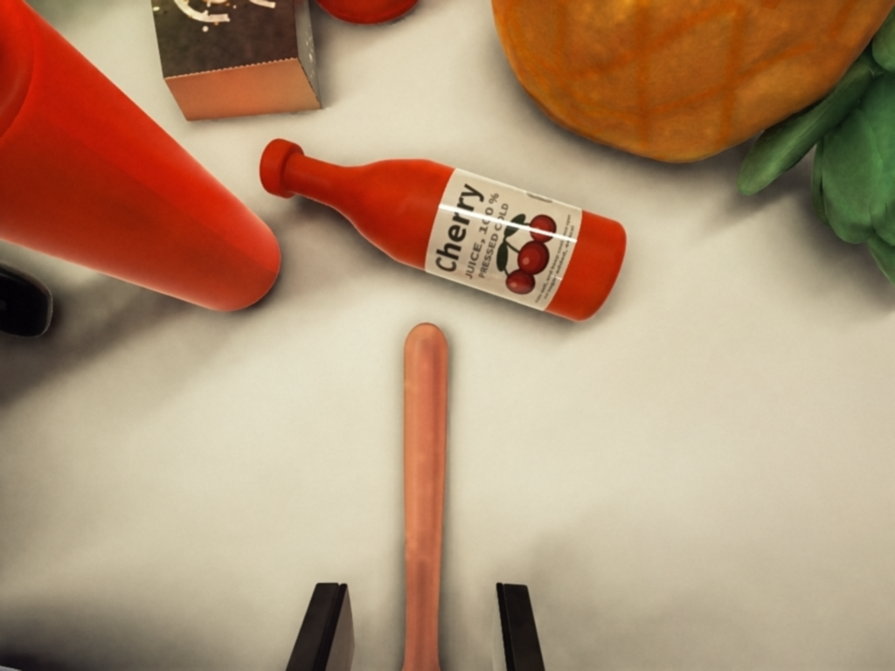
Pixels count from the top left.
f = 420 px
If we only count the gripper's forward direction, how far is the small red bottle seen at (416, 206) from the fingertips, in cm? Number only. 4.5
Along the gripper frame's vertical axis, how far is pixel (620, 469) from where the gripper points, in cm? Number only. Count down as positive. -1.1
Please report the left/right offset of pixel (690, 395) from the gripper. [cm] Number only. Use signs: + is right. 8.8
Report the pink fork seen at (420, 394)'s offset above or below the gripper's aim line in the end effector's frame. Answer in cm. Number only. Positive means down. -3.7
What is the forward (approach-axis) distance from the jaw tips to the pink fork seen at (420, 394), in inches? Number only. 1.8
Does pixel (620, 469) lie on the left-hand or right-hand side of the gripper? right
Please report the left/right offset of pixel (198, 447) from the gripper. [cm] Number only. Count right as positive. -7.4
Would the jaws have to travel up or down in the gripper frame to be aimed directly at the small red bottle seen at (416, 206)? up
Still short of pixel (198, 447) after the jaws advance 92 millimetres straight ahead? Nope
